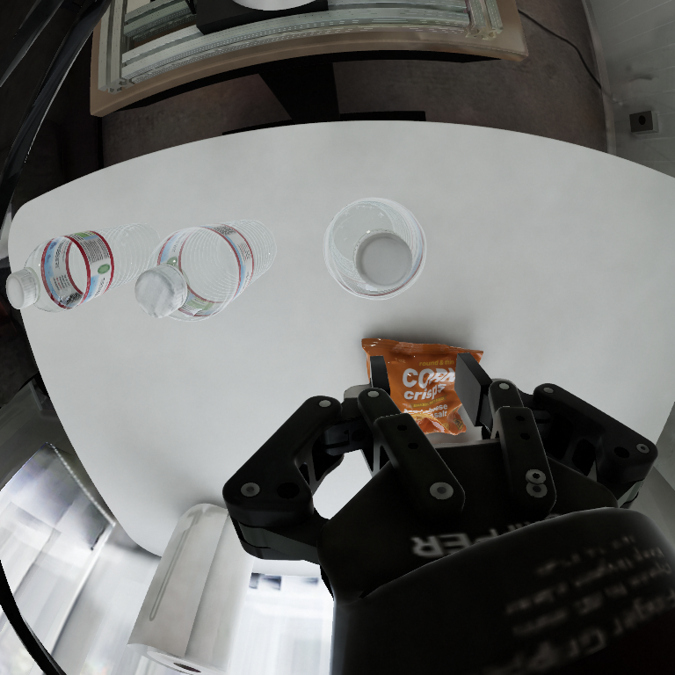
The white paper towel roll seen at (185, 618) appears at a camera distance of 0.291 meters.
Ranking the surface at (624, 233) and the water bottle seen at (198, 252) by depth, the farther comes out as the surface at (624, 233).
Looking through the camera, the surface at (637, 424) is about 0.432 meters away.
The depth of the surface at (586, 287) is 0.345 meters.
The depth at the surface at (395, 235) is 0.148 meters.
